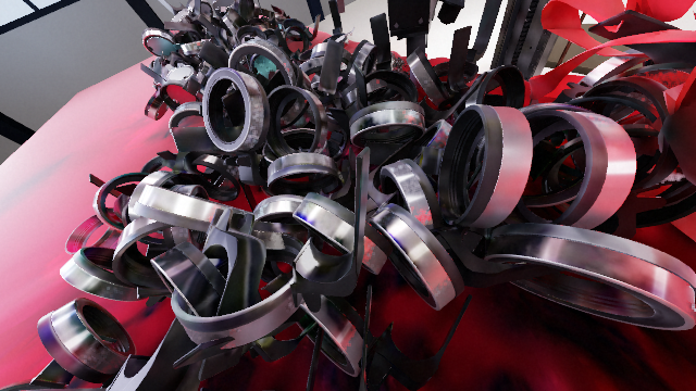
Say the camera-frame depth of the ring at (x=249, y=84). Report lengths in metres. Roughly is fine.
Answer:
Approx. 0.17m.
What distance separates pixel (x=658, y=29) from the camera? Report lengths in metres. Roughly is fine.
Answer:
Approx. 0.12m.
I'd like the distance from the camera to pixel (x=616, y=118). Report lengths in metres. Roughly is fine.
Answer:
Approx. 0.21m.
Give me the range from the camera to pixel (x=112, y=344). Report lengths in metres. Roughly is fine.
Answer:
Approx. 0.20m.
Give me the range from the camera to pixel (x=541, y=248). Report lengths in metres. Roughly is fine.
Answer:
Approx. 0.10m.
